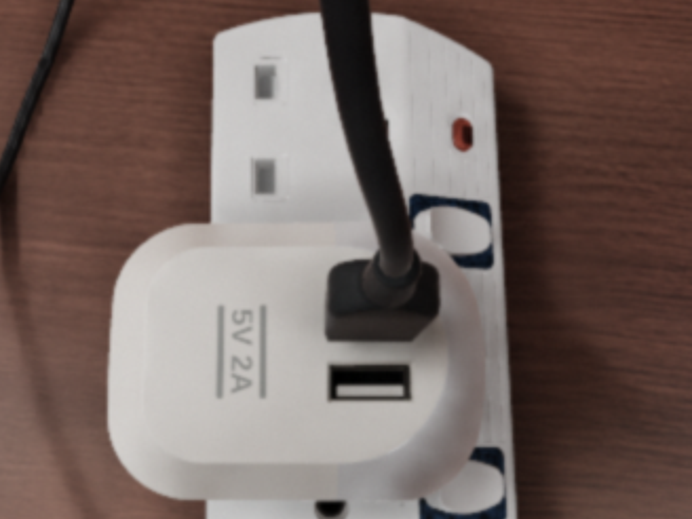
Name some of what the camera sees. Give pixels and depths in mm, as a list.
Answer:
- white charger adapter [205, 393]: 112 mm
- black plug [368, 309]: 89 mm

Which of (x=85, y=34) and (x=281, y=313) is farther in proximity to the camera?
(x=85, y=34)

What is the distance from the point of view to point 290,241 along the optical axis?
121 mm

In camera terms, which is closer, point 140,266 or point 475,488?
point 140,266

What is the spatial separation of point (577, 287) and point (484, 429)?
5.0 cm

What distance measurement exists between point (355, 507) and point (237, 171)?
7.6 centimetres

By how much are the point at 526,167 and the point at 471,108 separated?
28mm

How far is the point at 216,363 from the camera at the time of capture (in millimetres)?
114

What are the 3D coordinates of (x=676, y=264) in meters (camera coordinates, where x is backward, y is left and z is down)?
(-0.185, -0.082, 0.002)

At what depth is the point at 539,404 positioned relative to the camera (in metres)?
0.17

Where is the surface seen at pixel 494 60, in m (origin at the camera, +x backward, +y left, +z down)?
(-0.196, -0.039, -0.052)

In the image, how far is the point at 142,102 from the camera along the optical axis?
0.19 meters

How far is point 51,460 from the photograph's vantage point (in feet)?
0.54

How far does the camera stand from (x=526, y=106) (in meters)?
0.19

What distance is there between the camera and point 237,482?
11.4 cm

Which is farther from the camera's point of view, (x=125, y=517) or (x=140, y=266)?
(x=125, y=517)

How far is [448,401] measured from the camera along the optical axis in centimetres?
11.5

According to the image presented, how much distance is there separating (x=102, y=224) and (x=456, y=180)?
88 mm
